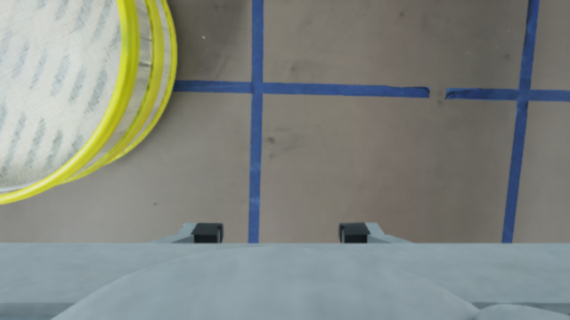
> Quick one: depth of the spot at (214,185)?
Approximately 43.1 cm
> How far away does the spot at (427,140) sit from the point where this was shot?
Approximately 42.4 cm
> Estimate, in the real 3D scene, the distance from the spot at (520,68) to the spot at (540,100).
Approximately 3.4 cm
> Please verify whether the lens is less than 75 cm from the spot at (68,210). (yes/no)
Yes
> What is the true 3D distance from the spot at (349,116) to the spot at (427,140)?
Approximately 7.4 cm
